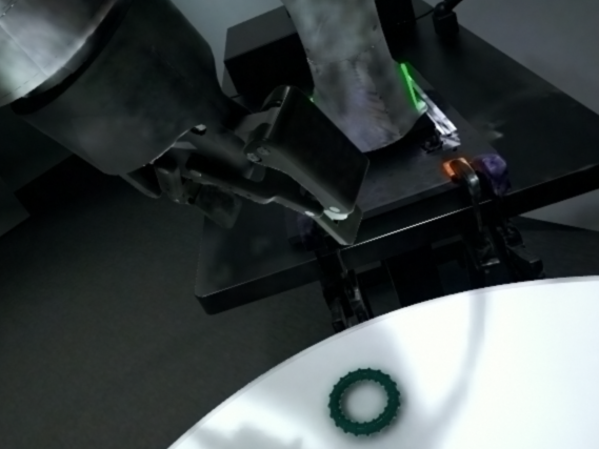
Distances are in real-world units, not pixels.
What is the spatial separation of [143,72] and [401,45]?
1.094m

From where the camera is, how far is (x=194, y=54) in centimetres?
20.1

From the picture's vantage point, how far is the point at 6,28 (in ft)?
0.481

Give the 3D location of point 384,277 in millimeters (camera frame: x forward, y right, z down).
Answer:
(1991, 325, 199)

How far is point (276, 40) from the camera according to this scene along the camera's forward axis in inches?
48.58

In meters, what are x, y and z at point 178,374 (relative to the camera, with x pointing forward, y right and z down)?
(2.084, -0.492, 0.607)

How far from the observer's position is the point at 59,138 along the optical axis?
19.5cm

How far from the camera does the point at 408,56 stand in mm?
1108

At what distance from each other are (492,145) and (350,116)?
0.209m

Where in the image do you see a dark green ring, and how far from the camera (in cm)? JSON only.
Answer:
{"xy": [365, 429], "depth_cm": 43.3}

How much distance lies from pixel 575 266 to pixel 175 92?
1.960m

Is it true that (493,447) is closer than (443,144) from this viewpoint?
Yes

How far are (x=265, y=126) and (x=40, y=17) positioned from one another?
84mm

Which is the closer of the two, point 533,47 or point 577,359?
point 577,359

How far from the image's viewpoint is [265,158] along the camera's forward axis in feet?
0.671

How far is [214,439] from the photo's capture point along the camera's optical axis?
19.22 inches

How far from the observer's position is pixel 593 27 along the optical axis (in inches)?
58.91

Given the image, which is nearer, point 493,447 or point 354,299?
point 493,447
